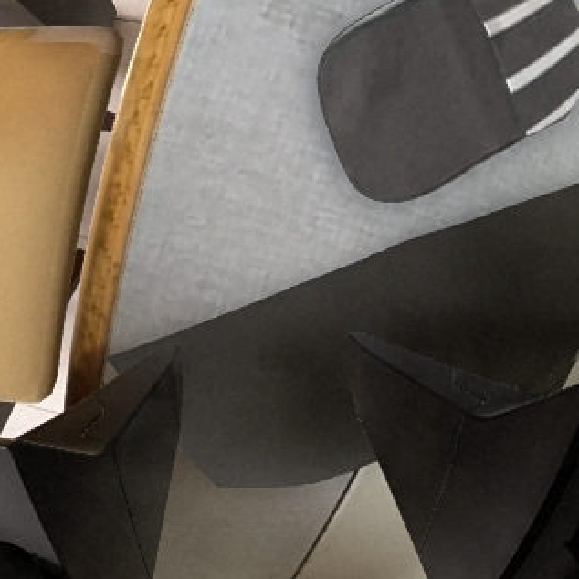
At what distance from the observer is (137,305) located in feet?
0.446

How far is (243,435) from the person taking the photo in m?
0.162

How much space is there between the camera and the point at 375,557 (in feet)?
0.736

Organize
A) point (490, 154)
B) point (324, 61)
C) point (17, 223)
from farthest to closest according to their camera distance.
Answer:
point (17, 223)
point (490, 154)
point (324, 61)

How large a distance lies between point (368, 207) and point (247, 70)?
0.201ft

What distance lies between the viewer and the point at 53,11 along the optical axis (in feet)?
1.240

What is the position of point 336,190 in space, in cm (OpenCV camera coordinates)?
(1.6, -3.3, 14.1)

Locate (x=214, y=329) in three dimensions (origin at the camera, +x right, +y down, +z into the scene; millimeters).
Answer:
(-25, 14, 144)

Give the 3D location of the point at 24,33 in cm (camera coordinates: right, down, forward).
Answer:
(-25.3, -24.1, 30.6)

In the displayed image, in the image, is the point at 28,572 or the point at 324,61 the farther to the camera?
the point at 324,61

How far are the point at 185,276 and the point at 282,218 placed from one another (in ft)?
0.121

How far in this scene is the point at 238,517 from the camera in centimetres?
18.2

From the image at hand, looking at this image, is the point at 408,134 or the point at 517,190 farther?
the point at 517,190

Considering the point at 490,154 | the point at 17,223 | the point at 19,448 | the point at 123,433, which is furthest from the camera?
the point at 17,223

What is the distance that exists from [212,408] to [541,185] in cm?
16.5

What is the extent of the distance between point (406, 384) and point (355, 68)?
9.8 cm

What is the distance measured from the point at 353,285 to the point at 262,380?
0.047 metres

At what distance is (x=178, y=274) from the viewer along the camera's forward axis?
0.446ft

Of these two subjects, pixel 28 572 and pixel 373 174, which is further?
pixel 373 174

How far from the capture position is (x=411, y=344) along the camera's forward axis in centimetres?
16.7

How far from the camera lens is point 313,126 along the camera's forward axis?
131 millimetres

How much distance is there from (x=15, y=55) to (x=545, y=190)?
435mm

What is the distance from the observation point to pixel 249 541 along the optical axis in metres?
0.191
